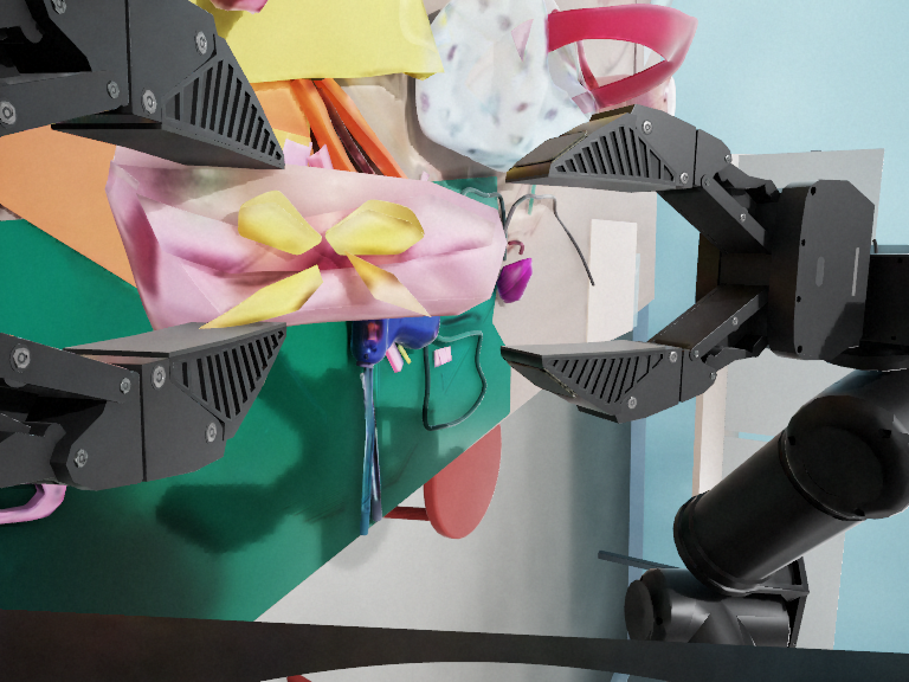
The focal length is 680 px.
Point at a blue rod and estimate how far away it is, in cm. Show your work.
Location: (368, 462)
Opposite edges: (366, 535), (370, 368)
Span in pixels = √((370 - 366)² + (535 - 368)²) = 167 px
Physical span ≈ 13.9 cm
Depth = focal length · physical span / span in pixels = 680 · 13.9 / 167 = 56.6 cm
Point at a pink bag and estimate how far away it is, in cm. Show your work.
Location: (378, 262)
Opposite edges: (120, 236), (497, 275)
Span in pixels = √((497 - 120)² + (275 - 236)²) = 379 px
Physical span ≈ 11.8 cm
Depth = focal length · physical span / span in pixels = 680 · 11.8 / 379 = 21.2 cm
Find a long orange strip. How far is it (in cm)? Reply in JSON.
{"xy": [391, 169], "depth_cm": 55.6}
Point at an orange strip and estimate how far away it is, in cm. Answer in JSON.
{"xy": [315, 101], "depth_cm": 47.1}
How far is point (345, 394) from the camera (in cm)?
54.8
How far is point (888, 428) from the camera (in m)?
0.369
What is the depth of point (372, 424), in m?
0.561
